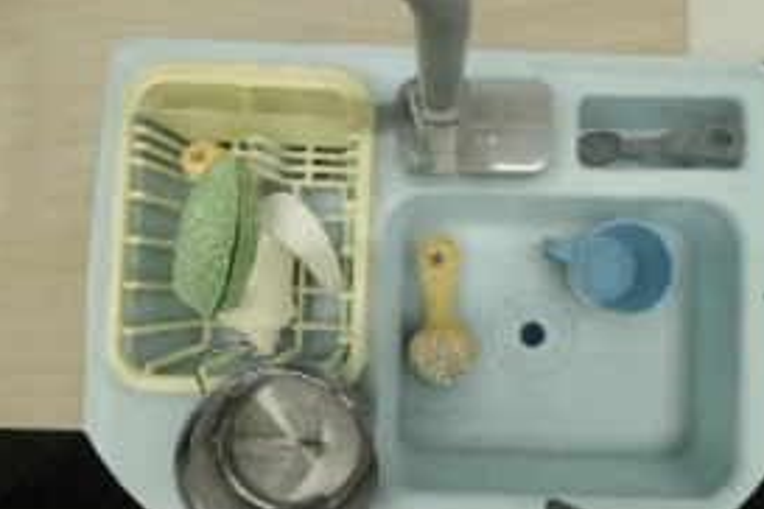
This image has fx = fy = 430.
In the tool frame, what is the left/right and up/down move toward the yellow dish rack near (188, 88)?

Left: 14.6 centimetres and up: 13.6 centimetres.

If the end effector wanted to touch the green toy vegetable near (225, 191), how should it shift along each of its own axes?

Left: 11.6 centimetres, up: 8.3 centimetres and forward: 12.2 centimetres.

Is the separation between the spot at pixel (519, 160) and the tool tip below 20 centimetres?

Yes.

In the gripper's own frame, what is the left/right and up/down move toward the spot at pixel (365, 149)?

Left: 4.2 centimetres and up: 10.4 centimetres.

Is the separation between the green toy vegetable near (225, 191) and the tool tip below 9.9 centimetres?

No.

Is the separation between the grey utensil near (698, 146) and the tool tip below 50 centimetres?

Yes.

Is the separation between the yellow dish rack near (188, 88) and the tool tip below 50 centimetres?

Yes.

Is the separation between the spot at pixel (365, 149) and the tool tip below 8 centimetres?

No.

